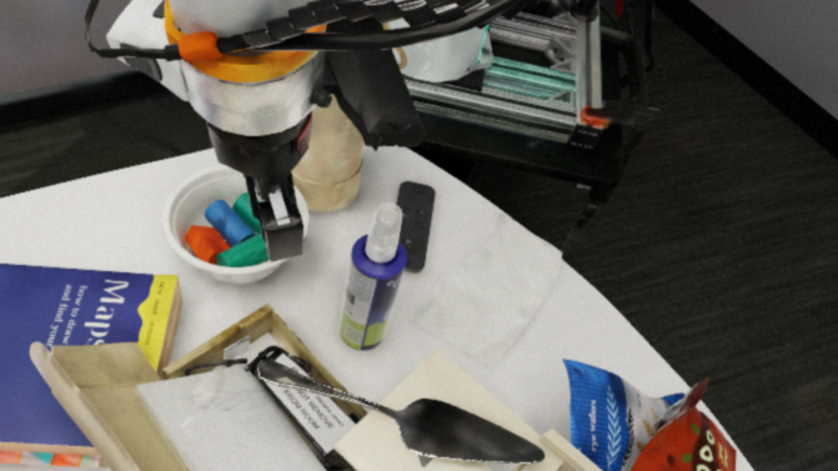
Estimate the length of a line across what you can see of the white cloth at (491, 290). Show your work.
Actual size ≈ 10.8 cm
Edge pixels: (456, 263), (530, 319)
Size in the image = sqrt((530 - 456)^2 + (319 - 263)^2) = 93 px
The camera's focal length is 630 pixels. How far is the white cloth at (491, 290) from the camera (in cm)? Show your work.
Distance from the camera = focal length * actual size / size in the image = 630 * 10.8 / 93 = 73.2 cm
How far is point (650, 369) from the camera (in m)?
0.71
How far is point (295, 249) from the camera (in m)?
0.49
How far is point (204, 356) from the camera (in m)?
0.61
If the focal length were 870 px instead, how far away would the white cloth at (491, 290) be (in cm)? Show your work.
Distance from the camera = focal length * actual size / size in the image = 870 * 10.8 / 93 = 101.0 cm
